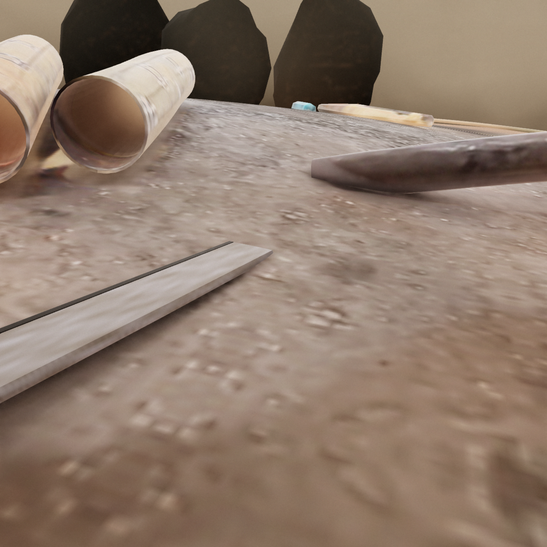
Q1. How distant is pixel (183, 264) from the dark tapered rod at (398, 172)?
Options: 33.6 centimetres | 20.9 centimetres
A1. 20.9 centimetres

Q2. What depth does the camera see pixel (169, 98) at?
Options: 35.6 centimetres | 20.4 centimetres
A2. 35.6 centimetres

Q3. What depth does the camera see pixel (96, 99) at?
Options: 24.9 centimetres | 12.0 centimetres | 35.7 centimetres | 17.3 centimetres
A3. 35.7 centimetres

Q4. How much farther from the camera is pixel (314, 169) than pixel (152, 94)?
Options: 2.4 centimetres | 6.1 centimetres | 3.8 centimetres | 1.5 centimetres
A4. 6.1 centimetres

Q5. How far from pixel (127, 100) is the hollow tube at (85, 110)?
Options: 7.9 centimetres | 11.2 centimetres
A5. 11.2 centimetres

Q6. So how far away from us is the dark tapered rod at (398, 172) in this picture?
Options: 51.4 centimetres | 35.7 centimetres | 73.9 centimetres
A6. 35.7 centimetres

